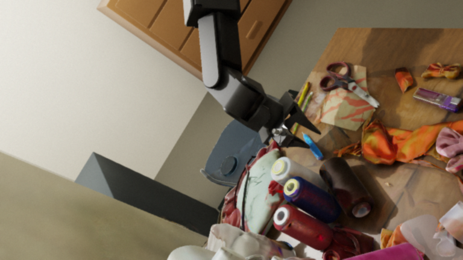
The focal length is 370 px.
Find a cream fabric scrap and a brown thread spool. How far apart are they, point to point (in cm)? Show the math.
Cream fabric scrap: pixel (343, 114), depth ≈ 76.2 cm
Brown thread spool: pixel (345, 185), depth ≈ 61.6 cm
Difference across the image ≈ 13.0 cm
Depth difference = 76.2 − 61.6 = 14.6 cm
Total distance = √(difference across the image² + depth difference²) = √(13.0² + 14.6²) = 19.5 cm
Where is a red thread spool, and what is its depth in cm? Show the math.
Location: (293, 219)
Opposite edges: (296, 239), (309, 215)
Size in the image = √((309 − 296)² + (239 − 215)²) = 27 px
Real size ≈ 4.5 cm
Depth = focal length × real size / size in the image = 370 × 4.5 / 27 = 61.7 cm
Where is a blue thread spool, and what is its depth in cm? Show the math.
Location: (324, 208)
Opposite edges: (305, 212), (319, 187)
Size in the image = √((319 − 305)² + (212 − 187)²) = 29 px
Real size ≈ 4.9 cm
Depth = focal length × real size / size in the image = 370 × 4.9 / 29 = 62.5 cm
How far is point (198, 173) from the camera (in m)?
2.57
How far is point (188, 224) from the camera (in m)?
1.56
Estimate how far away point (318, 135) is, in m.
0.79
